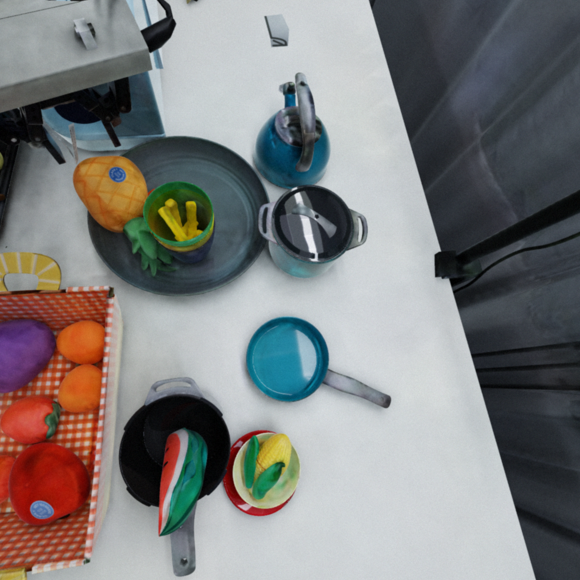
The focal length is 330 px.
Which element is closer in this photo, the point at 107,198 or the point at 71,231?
the point at 107,198

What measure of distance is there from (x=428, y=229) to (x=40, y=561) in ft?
2.103

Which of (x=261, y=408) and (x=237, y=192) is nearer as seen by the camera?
(x=261, y=408)

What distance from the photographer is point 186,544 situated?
13.79 inches

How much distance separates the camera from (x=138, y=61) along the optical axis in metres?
0.216

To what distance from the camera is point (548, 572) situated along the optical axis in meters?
0.871

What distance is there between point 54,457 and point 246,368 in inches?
9.05

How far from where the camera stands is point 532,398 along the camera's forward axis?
869mm

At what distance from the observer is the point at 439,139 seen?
3.768 feet

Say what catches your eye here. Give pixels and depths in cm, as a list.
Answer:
- teal pan (282, 353): 47.7 cm
- plush orange (74, 345): 39.6 cm
- red toy (32, 489): 33.1 cm
- dark lid (312, 215): 42.7 cm

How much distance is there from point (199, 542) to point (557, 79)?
3.493 ft

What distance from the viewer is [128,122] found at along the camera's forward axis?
0.465 metres

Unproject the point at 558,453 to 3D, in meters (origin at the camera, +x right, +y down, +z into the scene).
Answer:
(0.705, 0.429, 0.872)

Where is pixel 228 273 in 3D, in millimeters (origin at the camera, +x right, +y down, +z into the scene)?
(-90, -25, 488)

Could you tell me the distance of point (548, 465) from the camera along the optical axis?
0.935 m

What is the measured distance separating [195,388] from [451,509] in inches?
15.35

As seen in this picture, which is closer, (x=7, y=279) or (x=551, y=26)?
(x=7, y=279)

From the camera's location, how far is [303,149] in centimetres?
46.6
